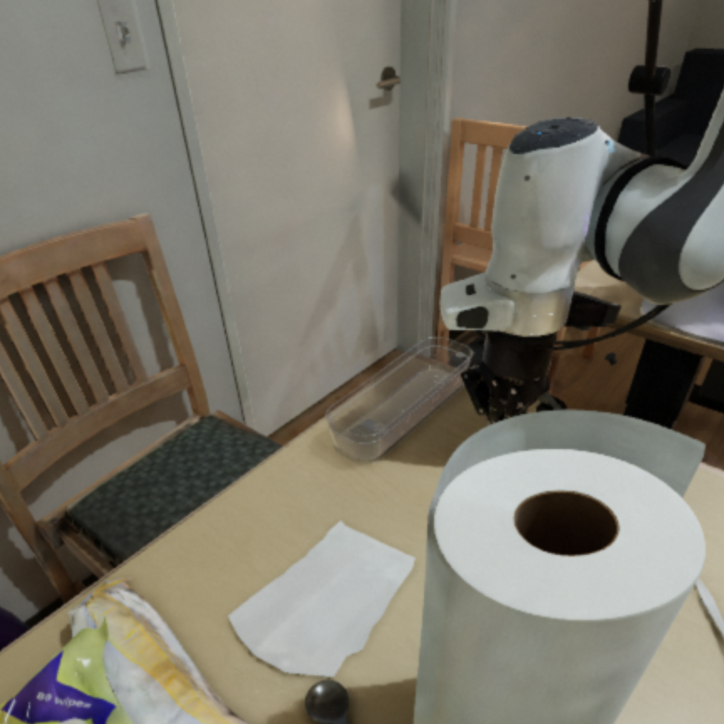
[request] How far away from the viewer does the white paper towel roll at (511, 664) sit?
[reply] 23 cm
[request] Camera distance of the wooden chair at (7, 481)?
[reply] 101 cm
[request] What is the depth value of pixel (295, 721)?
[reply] 43 cm
